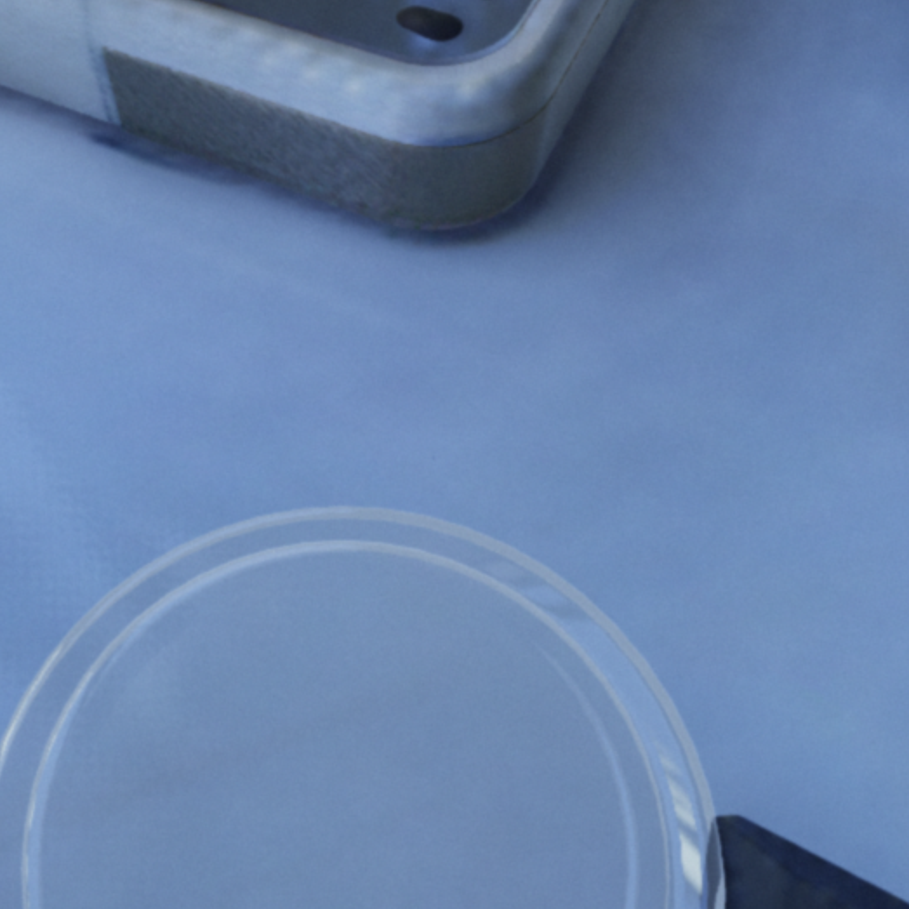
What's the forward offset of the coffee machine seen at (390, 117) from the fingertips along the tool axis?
Roughly 0.151 m ahead of the tips.

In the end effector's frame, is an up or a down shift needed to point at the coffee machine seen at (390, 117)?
It's up in the gripper's frame.

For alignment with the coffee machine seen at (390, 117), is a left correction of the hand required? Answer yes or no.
No

